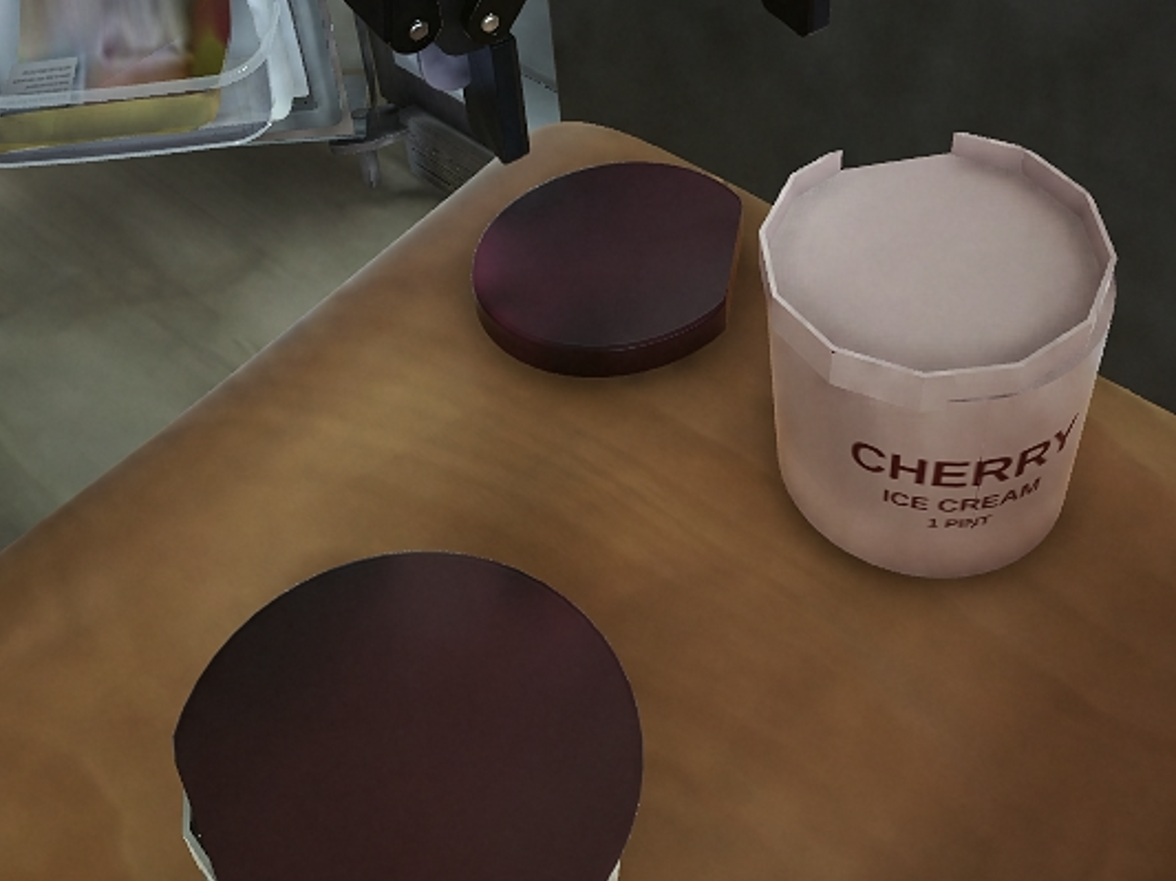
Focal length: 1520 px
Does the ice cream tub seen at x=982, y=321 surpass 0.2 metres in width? no
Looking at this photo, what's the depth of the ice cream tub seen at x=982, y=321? ~0.384 metres
